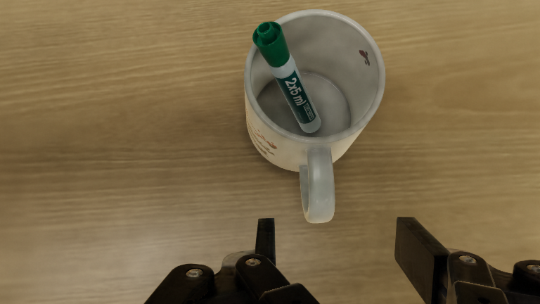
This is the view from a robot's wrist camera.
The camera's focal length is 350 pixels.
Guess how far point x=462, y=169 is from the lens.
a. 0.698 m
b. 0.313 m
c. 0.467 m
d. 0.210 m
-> b. 0.313 m
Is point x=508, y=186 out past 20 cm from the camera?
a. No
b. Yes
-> b. Yes
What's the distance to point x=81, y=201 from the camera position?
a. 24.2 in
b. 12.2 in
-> b. 12.2 in
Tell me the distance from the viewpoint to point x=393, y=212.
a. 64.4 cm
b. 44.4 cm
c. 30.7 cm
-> c. 30.7 cm
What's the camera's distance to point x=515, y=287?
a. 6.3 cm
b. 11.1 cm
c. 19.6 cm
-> b. 11.1 cm
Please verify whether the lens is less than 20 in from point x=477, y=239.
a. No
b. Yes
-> b. Yes
